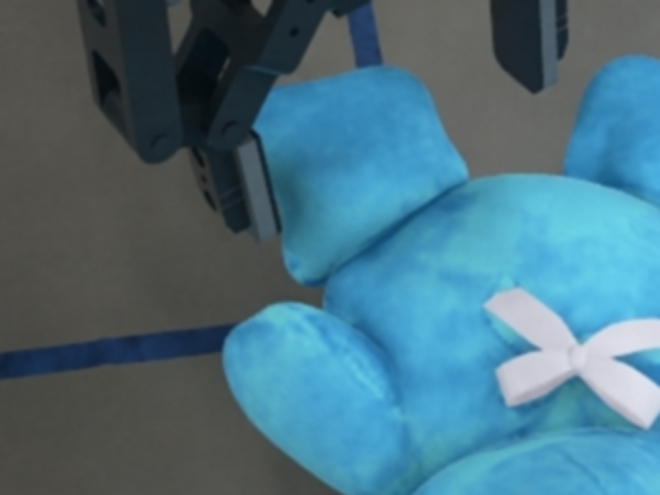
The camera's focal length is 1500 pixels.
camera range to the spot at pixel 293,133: 40cm
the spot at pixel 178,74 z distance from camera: 37cm
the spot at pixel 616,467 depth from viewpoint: 33cm
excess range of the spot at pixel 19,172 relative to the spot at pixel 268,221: 12cm
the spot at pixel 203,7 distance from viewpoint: 37cm
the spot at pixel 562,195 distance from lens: 40cm
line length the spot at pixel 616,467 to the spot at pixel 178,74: 14cm
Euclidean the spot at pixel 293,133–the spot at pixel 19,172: 15cm
